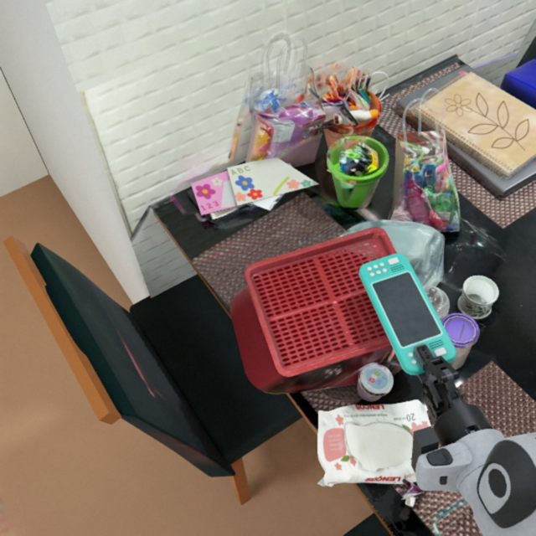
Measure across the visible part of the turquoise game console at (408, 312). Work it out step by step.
True size ≈ 9.1 cm
Edge pixels: (381, 325), (431, 302)
Apparent size = sqrt((431 - 381)^2 + (325 - 302)^2) = 55 px
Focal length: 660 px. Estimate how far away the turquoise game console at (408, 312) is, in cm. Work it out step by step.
Distance = focal length * true size / apparent size = 660 * 9.1 / 55 = 109.2 cm
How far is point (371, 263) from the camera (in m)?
1.130
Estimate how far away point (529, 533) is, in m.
0.755
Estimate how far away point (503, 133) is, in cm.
149.3
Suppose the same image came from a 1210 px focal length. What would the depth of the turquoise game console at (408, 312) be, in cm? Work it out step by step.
Distance = focal length * true size / apparent size = 1210 * 9.1 / 55 = 200.2 cm
